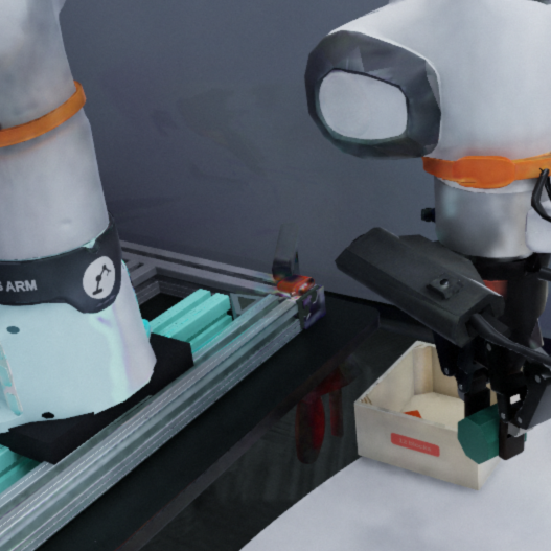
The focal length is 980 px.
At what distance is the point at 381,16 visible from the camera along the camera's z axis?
639 mm

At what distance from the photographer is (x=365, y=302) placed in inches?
106.01

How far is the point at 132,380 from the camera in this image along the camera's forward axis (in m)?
0.83

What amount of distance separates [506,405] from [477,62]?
25.9cm

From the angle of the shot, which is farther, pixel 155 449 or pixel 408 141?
pixel 155 449

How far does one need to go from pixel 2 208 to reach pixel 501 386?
38.8cm

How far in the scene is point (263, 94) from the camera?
2598 millimetres

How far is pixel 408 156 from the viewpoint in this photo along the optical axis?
647 mm

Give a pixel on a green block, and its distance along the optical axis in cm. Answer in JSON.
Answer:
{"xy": [484, 425], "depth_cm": 73.3}

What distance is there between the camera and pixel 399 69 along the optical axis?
0.61 meters

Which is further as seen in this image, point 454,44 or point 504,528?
point 504,528

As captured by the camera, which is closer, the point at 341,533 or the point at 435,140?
the point at 435,140

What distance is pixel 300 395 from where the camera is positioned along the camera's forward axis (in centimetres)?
91.3

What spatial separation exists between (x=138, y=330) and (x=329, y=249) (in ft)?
6.12

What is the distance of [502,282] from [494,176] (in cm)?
8.1

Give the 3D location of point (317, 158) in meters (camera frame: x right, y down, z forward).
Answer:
(0.112, -0.308, 2.583)

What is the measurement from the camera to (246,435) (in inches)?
33.48

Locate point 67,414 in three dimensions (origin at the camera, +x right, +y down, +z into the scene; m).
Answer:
(-0.167, 0.112, 0.802)
